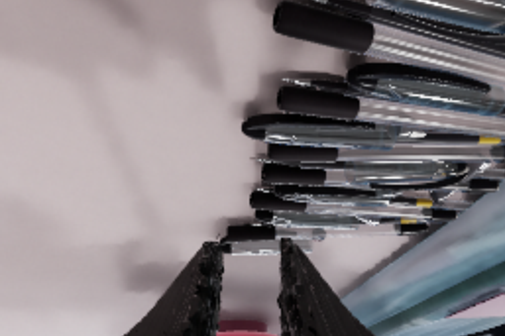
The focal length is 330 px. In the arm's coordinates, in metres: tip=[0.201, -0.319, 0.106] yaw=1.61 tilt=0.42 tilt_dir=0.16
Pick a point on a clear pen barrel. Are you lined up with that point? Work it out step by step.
Clear pen barrel: at (393, 114)
Spot straight below the gripper: (245, 134)
Gap right in the image ~ 0.054 m
Gap up in the image ~ 0.010 m
Image right, in the arm's axes = (cos(yaw), sin(yaw)) = (cos(1.61), sin(1.61)) = (-0.039, 0.999)
Image up, in the arm's axes = (-sin(yaw), cos(yaw)) = (-0.999, -0.039)
Move = gap right * image right + gap up * image up = 0.054 * (-0.039, 0.999) + 0.010 * (-0.999, -0.039) = (-0.012, 0.054) m
New position = tip + move = (0.201, -0.319) + (-0.012, 0.054) = (0.189, -0.265) m
Length of the move = sqrt((-0.012)**2 + 0.054**2) = 0.055 m
Lined up (within 0.02 m)? 0.055 >= 0.02, so no
